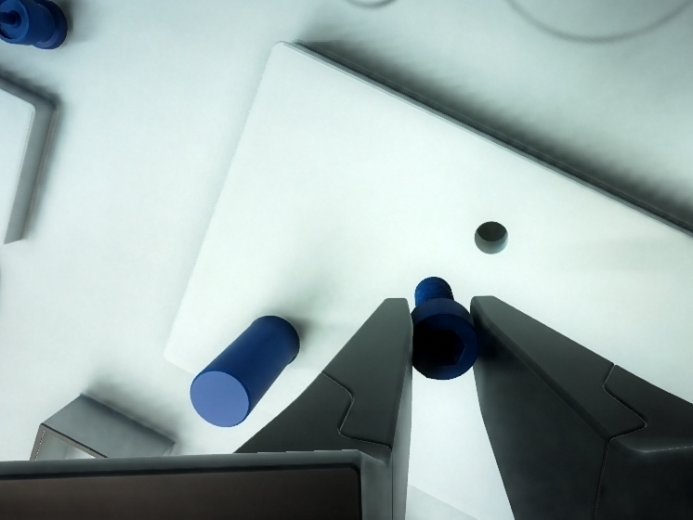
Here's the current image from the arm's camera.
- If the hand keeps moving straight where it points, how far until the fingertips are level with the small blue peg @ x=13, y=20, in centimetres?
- ~8.5cm
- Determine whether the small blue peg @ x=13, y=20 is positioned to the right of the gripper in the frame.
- No
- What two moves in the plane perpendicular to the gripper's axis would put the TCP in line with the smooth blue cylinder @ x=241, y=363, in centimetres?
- 4.4cm to the left, 2.8cm down
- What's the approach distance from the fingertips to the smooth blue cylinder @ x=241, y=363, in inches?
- ~1.2in
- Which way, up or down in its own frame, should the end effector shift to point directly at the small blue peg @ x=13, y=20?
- Up
